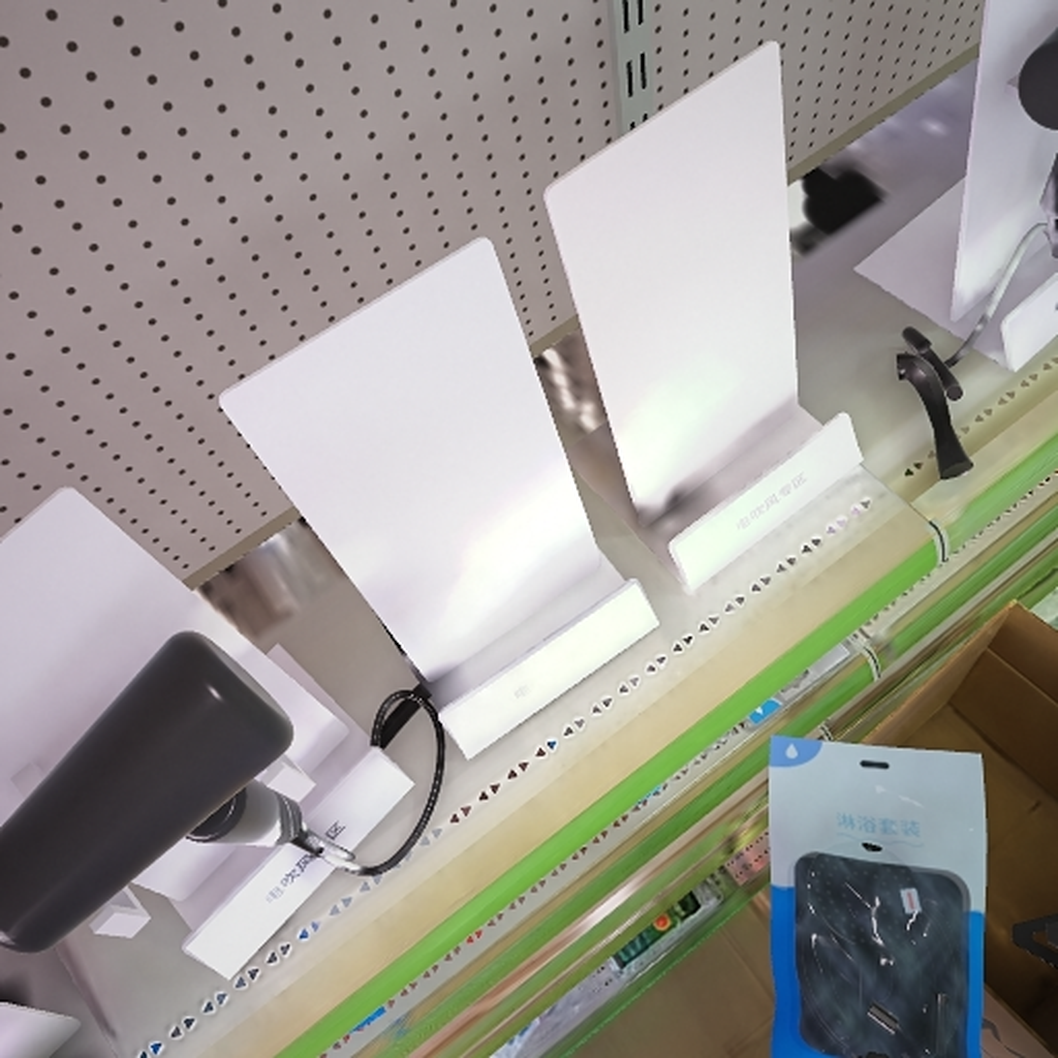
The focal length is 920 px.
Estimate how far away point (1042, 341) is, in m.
0.733
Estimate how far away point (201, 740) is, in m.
0.420
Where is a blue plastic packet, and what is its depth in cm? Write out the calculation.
Location: (918, 928)
Opposite edges: (771, 896), (985, 896)
Apparent size = 985 - 771 = 214 px
Actual size ≈ 16.2 cm
Depth = focal length * actual size / apparent size = 920 * 16.2 / 214 = 69.6 cm
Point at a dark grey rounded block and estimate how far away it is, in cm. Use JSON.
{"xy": [162, 753], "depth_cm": 41.6}
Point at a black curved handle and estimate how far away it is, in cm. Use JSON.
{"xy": [955, 461], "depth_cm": 67.6}
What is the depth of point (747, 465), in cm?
72.6
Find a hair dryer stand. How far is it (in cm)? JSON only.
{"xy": [645, 207], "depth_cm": 52.2}
